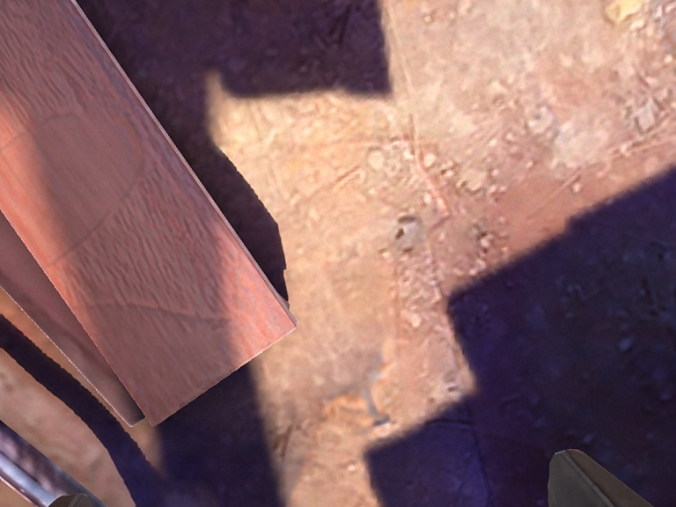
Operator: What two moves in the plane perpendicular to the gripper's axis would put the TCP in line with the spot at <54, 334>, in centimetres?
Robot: To line the gripper up with the spot at <54, 334> in its own frame, it should move 10.1 cm to the left and 3.1 cm down.
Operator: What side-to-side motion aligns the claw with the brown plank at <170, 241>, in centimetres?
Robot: I'd say 5.1 cm to the left.
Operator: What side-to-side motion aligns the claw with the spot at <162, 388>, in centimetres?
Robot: I'd say 5.5 cm to the left.
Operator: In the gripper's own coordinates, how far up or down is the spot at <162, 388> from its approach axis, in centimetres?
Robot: The gripper should go 3.8 cm down.
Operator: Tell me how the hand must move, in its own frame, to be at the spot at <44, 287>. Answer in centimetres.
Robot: Move the gripper 10.4 cm to the left, 1.5 cm down and 10.6 cm forward.
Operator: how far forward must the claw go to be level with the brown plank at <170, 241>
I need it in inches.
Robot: Still 3.8 in.
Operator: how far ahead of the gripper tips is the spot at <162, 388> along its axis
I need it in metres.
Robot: Estimated 0.071 m.
